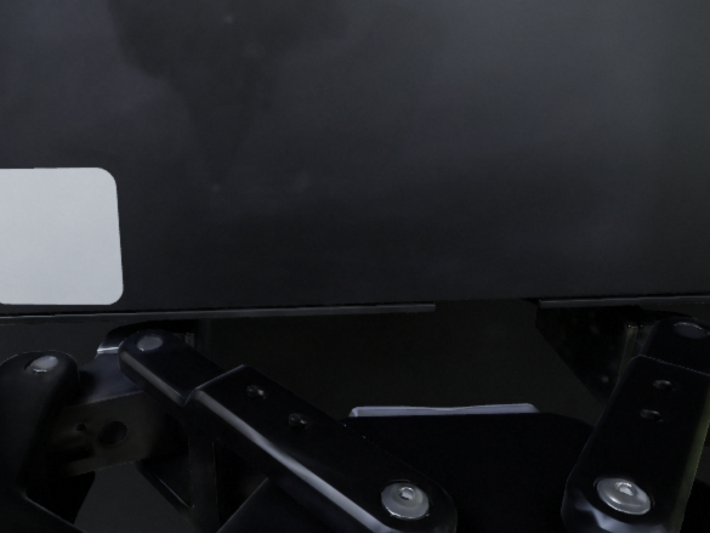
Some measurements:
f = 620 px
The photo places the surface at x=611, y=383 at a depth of 14.0 cm.
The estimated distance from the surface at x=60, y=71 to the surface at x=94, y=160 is 1.6 cm.
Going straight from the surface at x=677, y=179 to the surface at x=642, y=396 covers 4.6 cm.
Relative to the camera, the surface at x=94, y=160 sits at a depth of 10.5 cm.
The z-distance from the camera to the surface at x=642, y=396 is 9.8 cm.
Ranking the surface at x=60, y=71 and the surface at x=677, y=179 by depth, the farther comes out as the surface at x=677, y=179.
